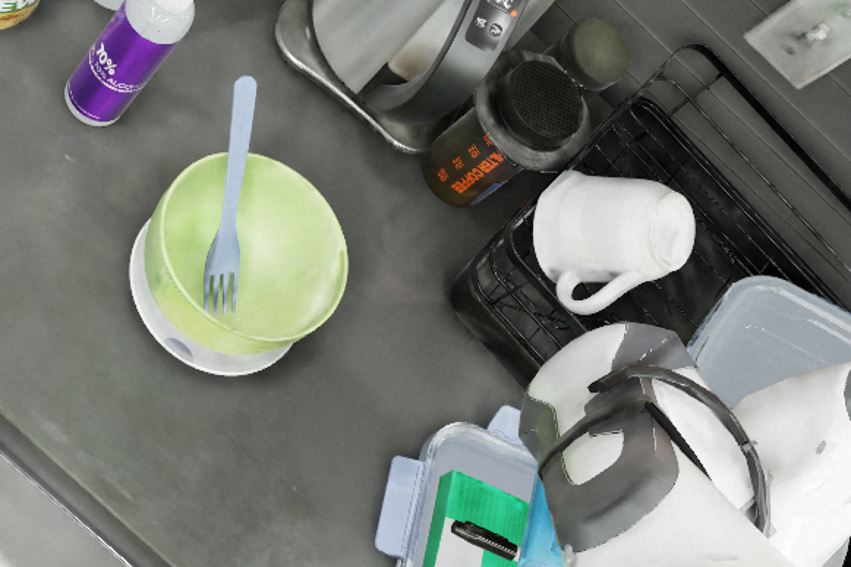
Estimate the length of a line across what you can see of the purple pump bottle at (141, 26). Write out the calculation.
Actual size: about 4.6 cm
Edge pixels: (120, 7), (170, 52)
Size in pixels = sqrt((170 - 120)^2 + (52 - 7)^2) = 67 px
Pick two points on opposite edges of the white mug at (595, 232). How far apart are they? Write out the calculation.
Actual size: about 11.8 cm
Edge pixels: (539, 264), (673, 191)
Size in pixels = sqrt((673 - 539)^2 + (264 - 191)^2) = 153 px
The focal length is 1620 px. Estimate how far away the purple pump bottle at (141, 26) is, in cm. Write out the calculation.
Depth = focal length * actual size / size in pixels = 1620 * 4.6 / 67 = 111.2 cm
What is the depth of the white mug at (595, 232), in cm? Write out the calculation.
Depth = focal length * actual size / size in pixels = 1620 * 11.8 / 153 = 124.9 cm
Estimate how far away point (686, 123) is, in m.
1.421
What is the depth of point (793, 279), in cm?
141.7
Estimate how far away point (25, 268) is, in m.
1.146
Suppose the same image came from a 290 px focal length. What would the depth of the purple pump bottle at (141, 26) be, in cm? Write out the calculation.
Depth = focal length * actual size / size in pixels = 290 * 4.6 / 67 = 19.9 cm
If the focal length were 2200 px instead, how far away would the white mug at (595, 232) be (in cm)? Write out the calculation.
Depth = focal length * actual size / size in pixels = 2200 * 11.8 / 153 = 169.7 cm
